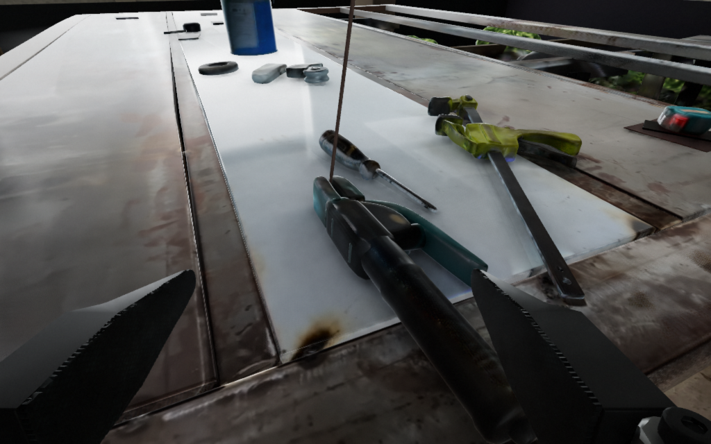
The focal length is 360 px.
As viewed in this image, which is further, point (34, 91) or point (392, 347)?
point (34, 91)

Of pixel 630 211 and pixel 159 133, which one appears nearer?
pixel 630 211

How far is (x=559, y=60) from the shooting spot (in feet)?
4.398

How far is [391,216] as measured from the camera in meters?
0.340

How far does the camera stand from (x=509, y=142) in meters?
0.498

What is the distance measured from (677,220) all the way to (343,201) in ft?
1.198

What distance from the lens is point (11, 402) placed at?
56 mm

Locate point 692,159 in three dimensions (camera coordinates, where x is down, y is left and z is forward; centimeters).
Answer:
(-9.0, -48.4, 51.9)

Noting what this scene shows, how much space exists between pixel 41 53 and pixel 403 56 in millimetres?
1307

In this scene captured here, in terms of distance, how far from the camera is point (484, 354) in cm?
20.5

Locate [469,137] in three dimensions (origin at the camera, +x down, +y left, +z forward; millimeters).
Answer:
(-122, -165, 524)

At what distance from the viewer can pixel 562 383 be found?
2.52 inches

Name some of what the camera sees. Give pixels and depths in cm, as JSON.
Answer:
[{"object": "teal tape measure", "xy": [686, 123], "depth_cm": 57.3}, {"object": "grooved metal roller", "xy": [317, 69], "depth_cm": 86.5}, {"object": "yellow green bar clamp", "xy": [500, 149], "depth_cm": 49.0}, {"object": "electrode holder", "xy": [470, 363], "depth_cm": 20.3}, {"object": "blue paint can", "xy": [255, 29], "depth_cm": 114.8}, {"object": "dark handled screwdriver", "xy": [347, 150], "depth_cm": 47.1}]

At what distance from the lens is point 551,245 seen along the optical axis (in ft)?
1.092

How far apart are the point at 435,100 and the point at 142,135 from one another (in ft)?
1.642

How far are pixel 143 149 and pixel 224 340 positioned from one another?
413mm

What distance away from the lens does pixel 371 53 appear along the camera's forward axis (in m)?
1.285

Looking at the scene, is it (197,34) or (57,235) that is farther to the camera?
(197,34)
